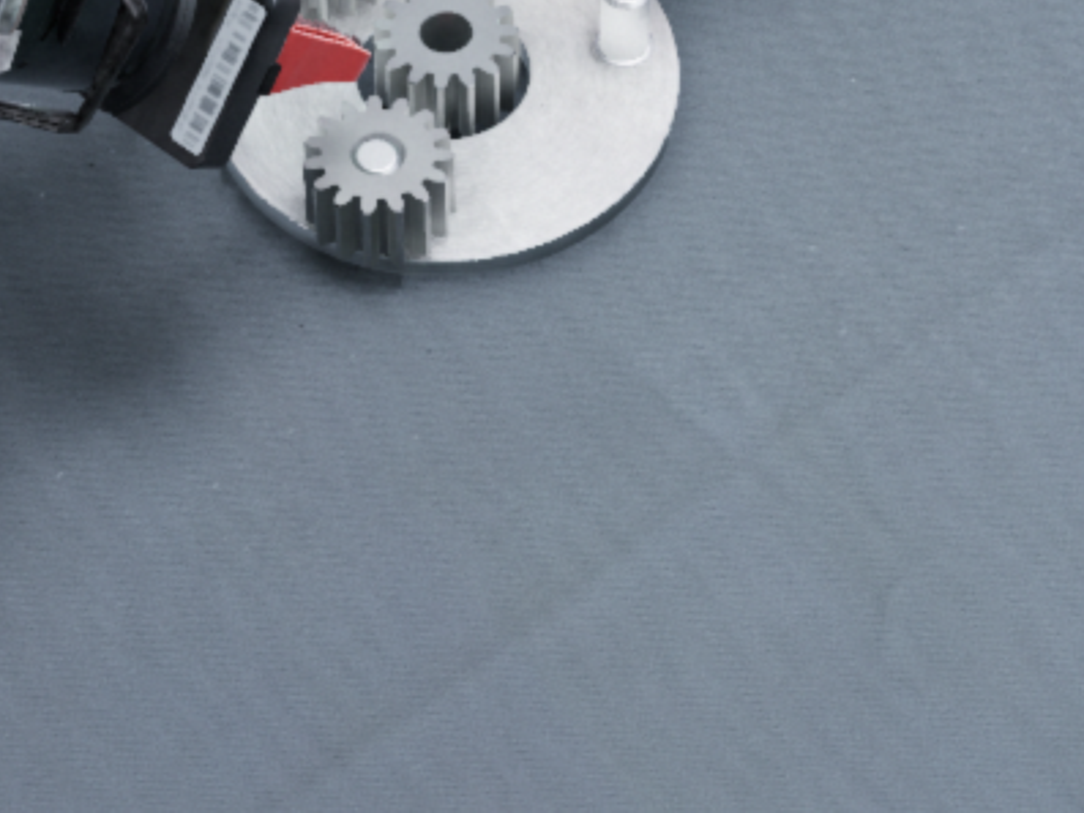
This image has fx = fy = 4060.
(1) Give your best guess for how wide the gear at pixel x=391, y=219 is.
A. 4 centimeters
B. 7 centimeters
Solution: A. 4 centimeters
